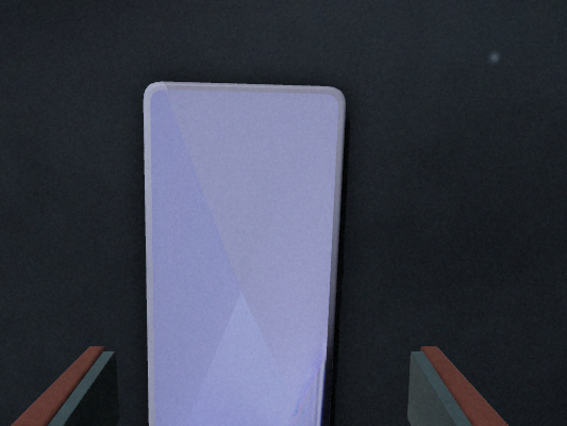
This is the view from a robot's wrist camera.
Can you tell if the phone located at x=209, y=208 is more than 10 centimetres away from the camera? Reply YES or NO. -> YES
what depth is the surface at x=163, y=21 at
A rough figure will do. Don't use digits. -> Eighteen centimetres
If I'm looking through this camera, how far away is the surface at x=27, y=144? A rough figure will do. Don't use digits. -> Nineteen centimetres
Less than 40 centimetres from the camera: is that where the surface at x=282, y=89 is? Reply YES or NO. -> YES
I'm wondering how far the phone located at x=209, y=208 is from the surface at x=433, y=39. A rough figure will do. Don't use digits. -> Ten centimetres
